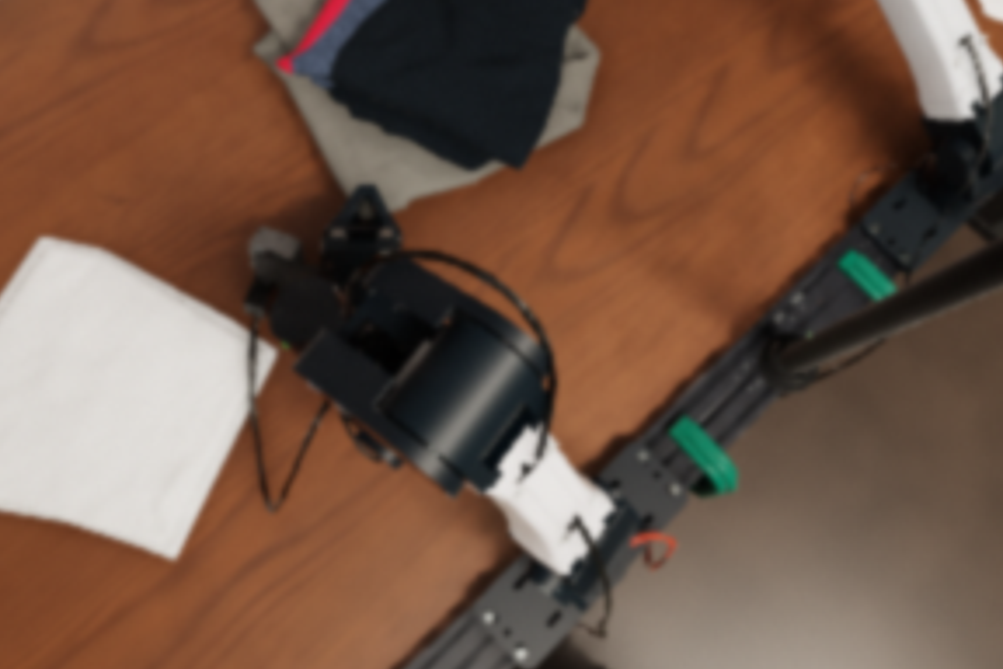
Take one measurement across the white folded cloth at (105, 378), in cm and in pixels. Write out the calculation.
Real span ~ 21.5 cm
Opposite edges: (39, 515), (154, 279)
Span in pixels = sqrt((154 - 39)**2 + (515 - 279)**2) = 263 px
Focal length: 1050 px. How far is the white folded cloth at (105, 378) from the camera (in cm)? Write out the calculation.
Depth = focal length * real span / span in pixels = 1050 * 21.5 / 263 = 85.8 cm
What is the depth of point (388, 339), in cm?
62.2
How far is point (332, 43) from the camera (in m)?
0.946
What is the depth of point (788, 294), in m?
0.984
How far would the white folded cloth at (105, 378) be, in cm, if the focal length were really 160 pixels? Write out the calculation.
Depth = focal length * real span / span in pixels = 160 * 21.5 / 263 = 13.1 cm
